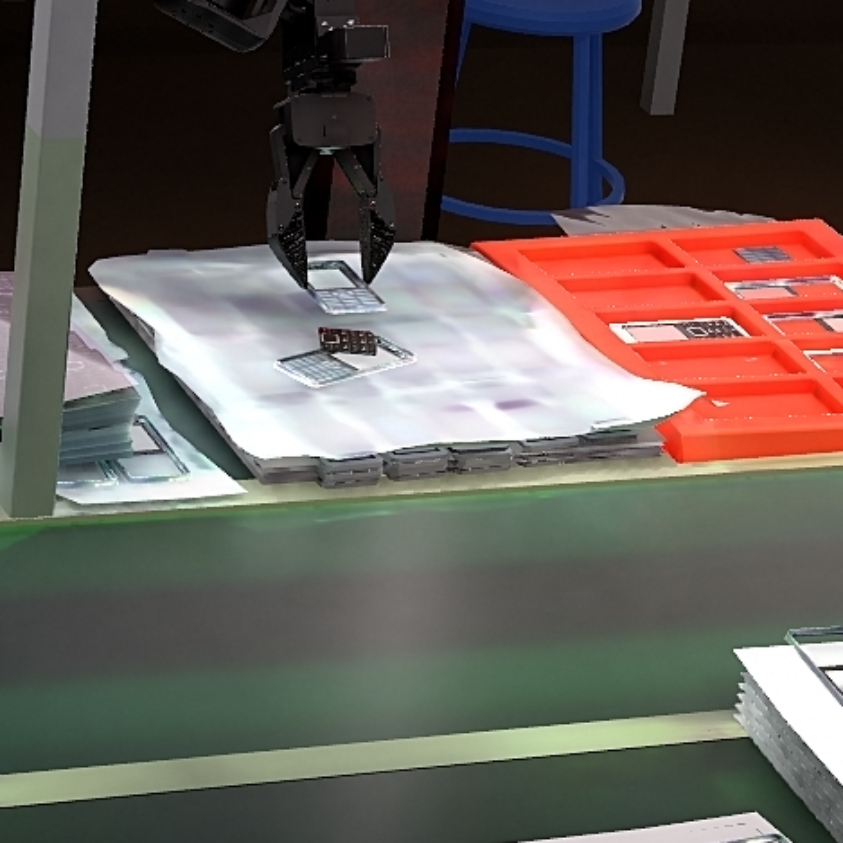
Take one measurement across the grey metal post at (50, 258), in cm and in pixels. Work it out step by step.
True size ≈ 4.9 cm
Edge pixels: (16, 256), (75, 261)
Apparent size = sqrt((75 - 16)^2 + (261 - 256)^2) = 59 px
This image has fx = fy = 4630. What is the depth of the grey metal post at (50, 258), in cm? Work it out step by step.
Depth = focal length * true size / apparent size = 4630 * 4.9 / 59 = 384.5 cm
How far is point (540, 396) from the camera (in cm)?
405.6
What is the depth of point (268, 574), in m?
3.73
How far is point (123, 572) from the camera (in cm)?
369.5
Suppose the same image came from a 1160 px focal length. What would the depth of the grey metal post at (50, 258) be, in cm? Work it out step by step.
Depth = focal length * true size / apparent size = 1160 * 4.9 / 59 = 96.3 cm
